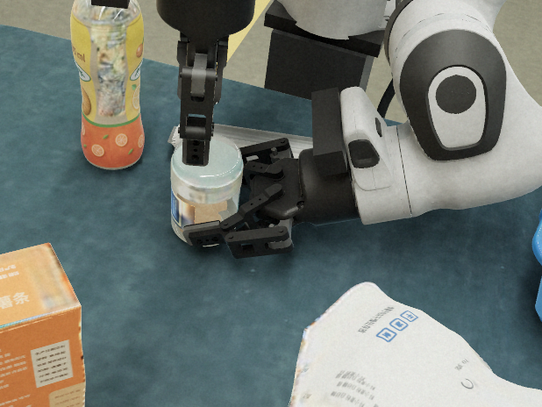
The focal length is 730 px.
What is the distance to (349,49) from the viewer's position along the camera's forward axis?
40.50 inches

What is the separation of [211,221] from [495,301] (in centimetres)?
29.4

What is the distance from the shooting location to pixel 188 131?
0.55 metres

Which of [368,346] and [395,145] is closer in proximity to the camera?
[368,346]

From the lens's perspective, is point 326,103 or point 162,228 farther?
point 162,228

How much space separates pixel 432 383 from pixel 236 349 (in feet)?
0.76

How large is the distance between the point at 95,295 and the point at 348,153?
0.869ft

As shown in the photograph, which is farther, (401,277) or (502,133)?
(401,277)

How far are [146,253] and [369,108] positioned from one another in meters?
0.26

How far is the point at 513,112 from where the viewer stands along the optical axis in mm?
611

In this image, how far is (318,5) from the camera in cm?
99.8

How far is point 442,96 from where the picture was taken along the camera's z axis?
0.59 meters

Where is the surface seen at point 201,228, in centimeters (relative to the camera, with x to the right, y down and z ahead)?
(-6.6, 2.4, 68.7)

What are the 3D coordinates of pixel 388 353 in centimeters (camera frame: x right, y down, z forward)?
(7.7, 9.8, 47.4)

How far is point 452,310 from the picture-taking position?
2.315 feet

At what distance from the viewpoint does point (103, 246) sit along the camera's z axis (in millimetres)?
711

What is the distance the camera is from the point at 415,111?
605 mm
